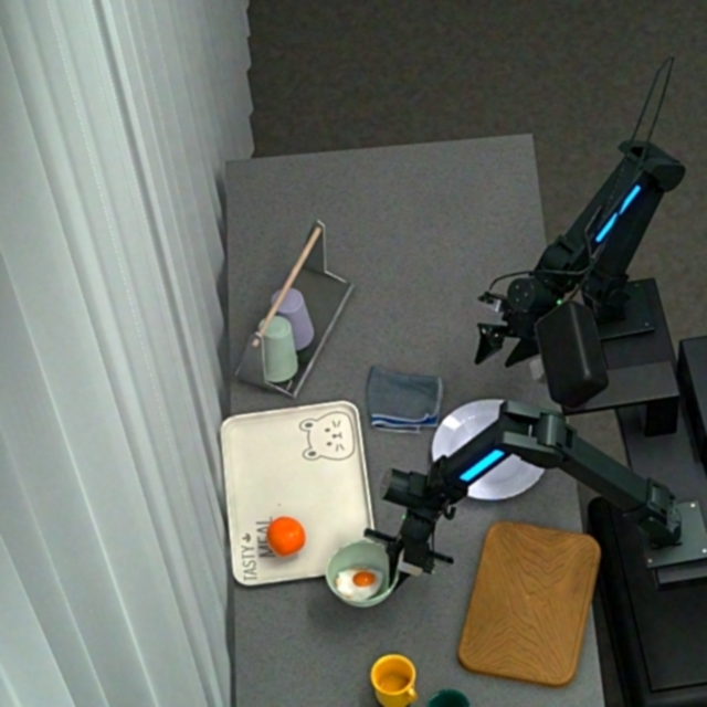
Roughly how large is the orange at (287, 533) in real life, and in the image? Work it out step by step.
True span ≈ 7.2 cm
Edge pixels: (271, 549), (299, 522)
Apparent span = sqrt((299 - 271)^2 + (549 - 522)^2) = 39 px
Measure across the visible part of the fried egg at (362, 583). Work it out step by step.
True span ≈ 8.7 cm
Edge pixels: (334, 583), (381, 583)
Apparent span = 381 - 334 = 47 px
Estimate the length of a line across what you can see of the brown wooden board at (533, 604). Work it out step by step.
True span ≈ 21.8 cm
Edge pixels: (471, 592), (588, 616)
Apparent span = sqrt((588 - 471)^2 + (616 - 592)^2) = 119 px
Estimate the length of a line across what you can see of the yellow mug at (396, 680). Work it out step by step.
True span ≈ 7.4 cm
Edge pixels: (372, 683), (414, 679)
Apparent span = sqrt((414 - 372)^2 + (683 - 679)^2) = 42 px
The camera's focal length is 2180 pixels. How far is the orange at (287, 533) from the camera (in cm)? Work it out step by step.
Depth = focal length * true span / apparent span = 2180 * 7.2 / 39 = 402.5 cm
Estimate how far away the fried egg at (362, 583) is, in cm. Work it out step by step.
Depth = focal length * true span / apparent span = 2180 * 8.7 / 47 = 403.5 cm
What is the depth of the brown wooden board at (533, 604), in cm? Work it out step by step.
Depth = focal length * true span / apparent span = 2180 * 21.8 / 119 = 399.4 cm
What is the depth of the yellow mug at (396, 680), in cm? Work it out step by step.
Depth = focal length * true span / apparent span = 2180 * 7.4 / 42 = 384.1 cm
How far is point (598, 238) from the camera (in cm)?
395.0
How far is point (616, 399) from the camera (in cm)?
394.2
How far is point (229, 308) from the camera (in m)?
4.45
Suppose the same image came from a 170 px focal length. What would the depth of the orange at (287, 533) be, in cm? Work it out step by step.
Depth = focal length * true span / apparent span = 170 * 7.2 / 39 = 31.4 cm
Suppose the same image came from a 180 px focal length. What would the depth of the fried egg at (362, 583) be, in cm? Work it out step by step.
Depth = focal length * true span / apparent span = 180 * 8.7 / 47 = 33.3 cm
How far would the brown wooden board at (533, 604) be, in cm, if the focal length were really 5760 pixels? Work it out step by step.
Depth = focal length * true span / apparent span = 5760 * 21.8 / 119 = 1055.2 cm
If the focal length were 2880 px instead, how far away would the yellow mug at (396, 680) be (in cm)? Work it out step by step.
Depth = focal length * true span / apparent span = 2880 * 7.4 / 42 = 507.4 cm
